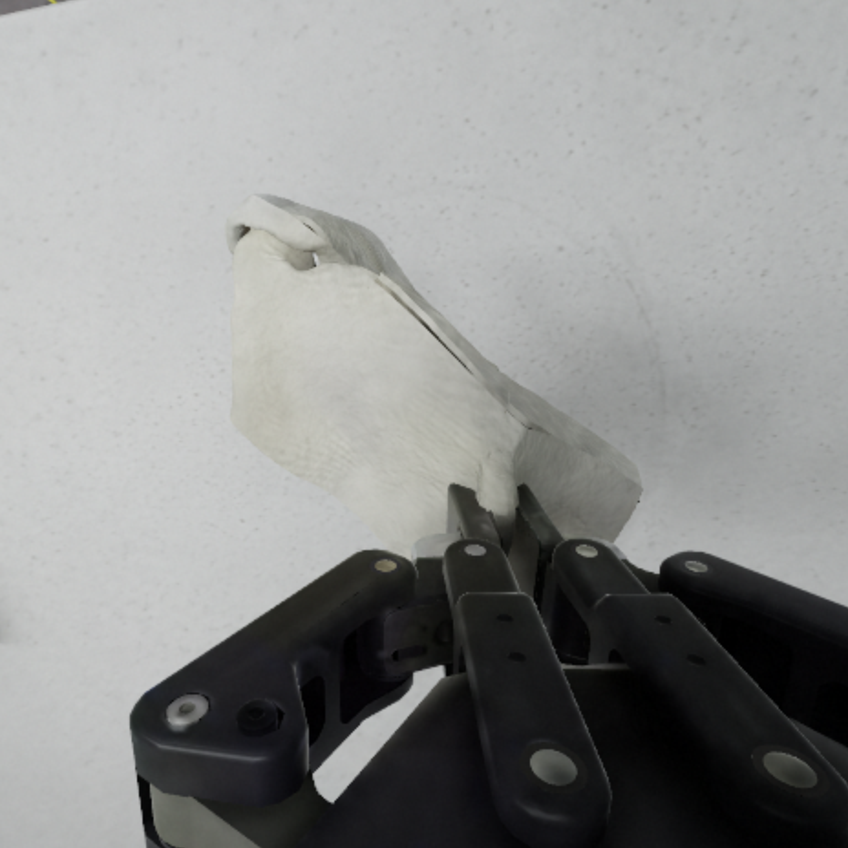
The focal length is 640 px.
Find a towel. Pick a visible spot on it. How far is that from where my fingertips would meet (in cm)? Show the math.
Where the fingertips would meet: pixel (485, 515), depth ≈ 17.1 cm
Towel: pixel (410, 424), depth ≈ 16.7 cm
Forward = object depth − fingertip depth = 16.7 − 17.1 = -0.4 cm
Right of the fingertips ≈ -2.0 cm
Down from the fingertips ≈ -2.4 cm
Straight-line distance = √(forward² + right² + down²) = √((-0.4)² + (-2.0)² + (-2.4)²) = 3.1 cm
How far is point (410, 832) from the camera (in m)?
0.069
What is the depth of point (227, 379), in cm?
35.1
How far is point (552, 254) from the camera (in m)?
0.318
